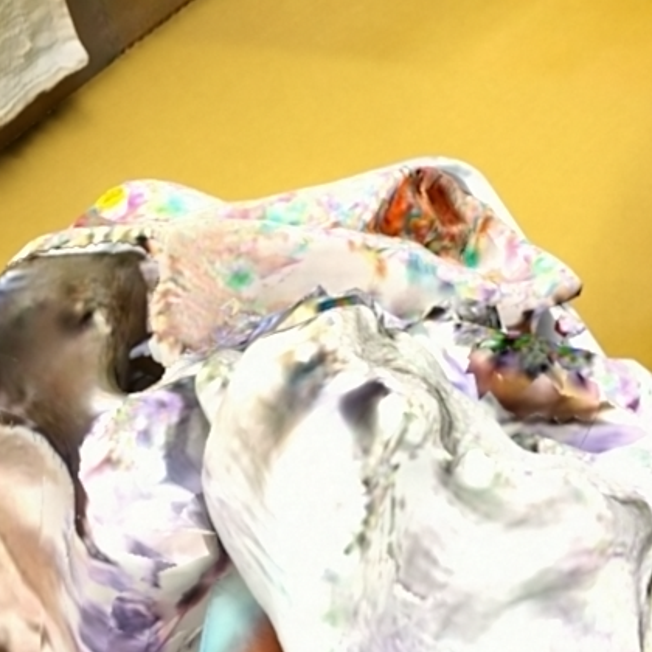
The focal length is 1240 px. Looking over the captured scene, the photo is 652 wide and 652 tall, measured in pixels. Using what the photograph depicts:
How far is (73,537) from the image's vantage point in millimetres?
377

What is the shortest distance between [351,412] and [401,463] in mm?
17

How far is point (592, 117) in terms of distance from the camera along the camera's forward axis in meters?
0.766

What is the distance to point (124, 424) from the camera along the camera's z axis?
36.2 cm

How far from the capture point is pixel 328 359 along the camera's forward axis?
0.305 metres

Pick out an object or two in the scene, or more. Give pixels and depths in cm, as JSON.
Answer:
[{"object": "white crumpled cloth", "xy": [497, 643], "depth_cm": 29.2}]

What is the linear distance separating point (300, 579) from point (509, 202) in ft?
1.535

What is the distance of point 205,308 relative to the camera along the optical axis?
1.339ft

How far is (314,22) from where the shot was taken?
34.39 inches

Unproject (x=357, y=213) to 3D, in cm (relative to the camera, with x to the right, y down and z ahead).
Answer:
(1.1, -3.9, 42.8)

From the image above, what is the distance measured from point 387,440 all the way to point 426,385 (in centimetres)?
2.1

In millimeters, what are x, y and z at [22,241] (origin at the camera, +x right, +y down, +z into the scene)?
(-183, -51, 743)

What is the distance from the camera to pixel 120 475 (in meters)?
0.354

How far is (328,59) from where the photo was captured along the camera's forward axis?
2.756ft
